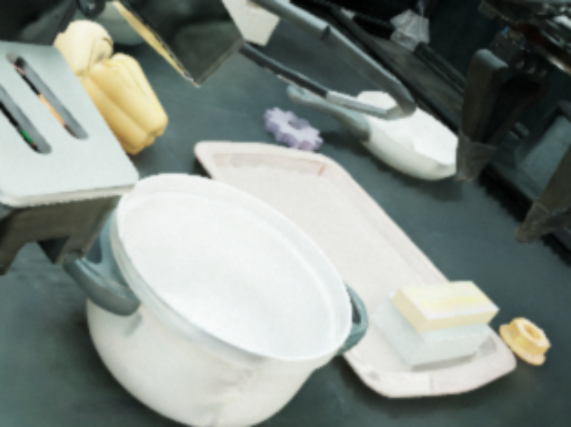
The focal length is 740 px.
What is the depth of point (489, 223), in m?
0.683
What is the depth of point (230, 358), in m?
0.282
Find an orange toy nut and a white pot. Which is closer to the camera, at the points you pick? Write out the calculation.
Orange toy nut: at (517, 340), depth: about 50.0 cm
White pot: at (214, 296), depth: about 39.1 cm
Depths: 39.1 < 50.0
Closer to the camera: white pot
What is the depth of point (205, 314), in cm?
37.6
